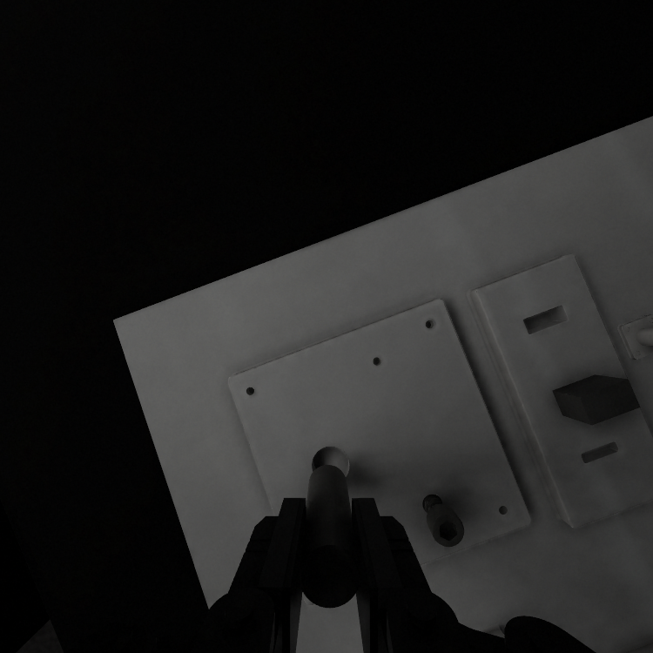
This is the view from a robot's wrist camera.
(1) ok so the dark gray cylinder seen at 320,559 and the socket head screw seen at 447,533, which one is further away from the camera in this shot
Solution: The socket head screw
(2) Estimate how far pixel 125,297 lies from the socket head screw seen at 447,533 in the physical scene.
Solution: 19.0 cm
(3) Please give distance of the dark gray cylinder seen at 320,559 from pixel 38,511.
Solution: 17.3 cm
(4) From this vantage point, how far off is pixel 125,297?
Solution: 16.3 cm
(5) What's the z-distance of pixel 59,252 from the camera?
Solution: 16.5 cm
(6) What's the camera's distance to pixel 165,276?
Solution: 16.2 cm
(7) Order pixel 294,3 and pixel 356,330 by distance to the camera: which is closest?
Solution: Pixel 356,330
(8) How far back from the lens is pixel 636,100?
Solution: 15.9 cm
